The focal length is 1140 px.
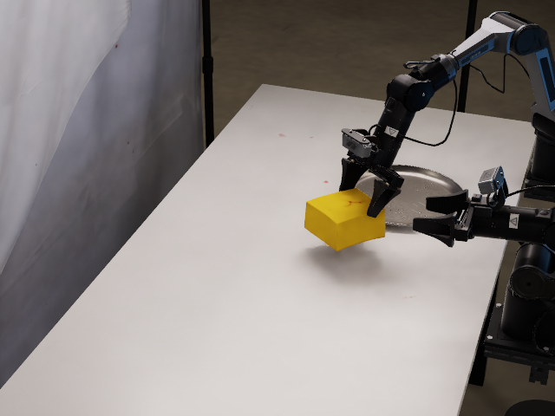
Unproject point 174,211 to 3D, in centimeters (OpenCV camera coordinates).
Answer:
(-21.0, 0.8, 232.1)

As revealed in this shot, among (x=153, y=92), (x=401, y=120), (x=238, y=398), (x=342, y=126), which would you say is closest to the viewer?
(x=238, y=398)

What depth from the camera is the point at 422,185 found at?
244.6 centimetres

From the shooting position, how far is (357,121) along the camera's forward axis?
272.3 cm

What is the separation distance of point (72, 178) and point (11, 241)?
35.3 cm

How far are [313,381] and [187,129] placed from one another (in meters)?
1.480

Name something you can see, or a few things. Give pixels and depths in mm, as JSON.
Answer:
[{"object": "yellow sponge", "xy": [332, 223], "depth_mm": 2109}]

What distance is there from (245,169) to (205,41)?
791 mm

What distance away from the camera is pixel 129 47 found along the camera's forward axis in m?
2.783

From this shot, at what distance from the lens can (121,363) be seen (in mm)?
1875

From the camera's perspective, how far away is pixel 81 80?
2512 millimetres

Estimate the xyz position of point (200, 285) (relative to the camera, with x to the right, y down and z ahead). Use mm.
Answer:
(-141, 142, 2085)

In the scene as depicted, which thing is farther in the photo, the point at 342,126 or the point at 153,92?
the point at 153,92

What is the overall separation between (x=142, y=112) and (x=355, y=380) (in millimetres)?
1239

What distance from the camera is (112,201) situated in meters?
2.794

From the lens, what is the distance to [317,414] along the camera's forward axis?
1774 millimetres

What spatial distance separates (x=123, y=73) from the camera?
9.126ft

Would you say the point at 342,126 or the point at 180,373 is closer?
the point at 180,373
